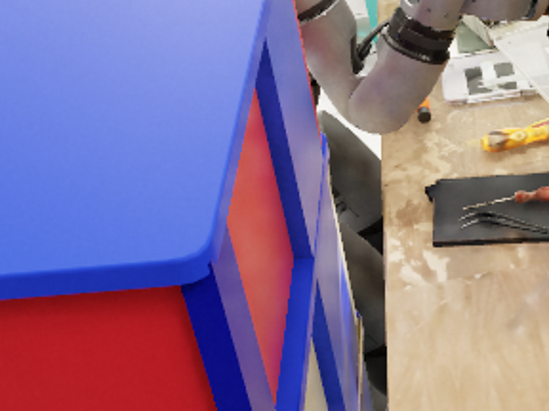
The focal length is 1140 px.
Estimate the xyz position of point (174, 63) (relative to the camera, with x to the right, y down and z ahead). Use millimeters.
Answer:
(-68, -96, 767)

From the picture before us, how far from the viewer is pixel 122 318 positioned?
64.5 cm

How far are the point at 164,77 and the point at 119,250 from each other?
7.24 inches

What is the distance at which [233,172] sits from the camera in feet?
2.19

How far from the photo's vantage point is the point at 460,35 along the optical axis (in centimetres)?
141.9

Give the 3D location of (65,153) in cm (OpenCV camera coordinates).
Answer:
(-12.9, -3.2, 69.9)

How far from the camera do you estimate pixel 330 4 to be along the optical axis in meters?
1.07

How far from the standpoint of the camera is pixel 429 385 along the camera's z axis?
0.97 metres

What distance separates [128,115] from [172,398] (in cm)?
18.1

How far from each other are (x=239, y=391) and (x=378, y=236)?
2.968 ft

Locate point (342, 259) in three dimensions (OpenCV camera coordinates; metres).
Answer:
(0.065, 0.052, 1.101)

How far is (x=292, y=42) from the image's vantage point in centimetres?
93.3

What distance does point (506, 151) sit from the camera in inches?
48.09

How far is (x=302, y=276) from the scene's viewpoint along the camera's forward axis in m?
0.91

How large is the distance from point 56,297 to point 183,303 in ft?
0.24

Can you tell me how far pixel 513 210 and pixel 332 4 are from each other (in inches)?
10.62

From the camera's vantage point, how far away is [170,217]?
62.2cm
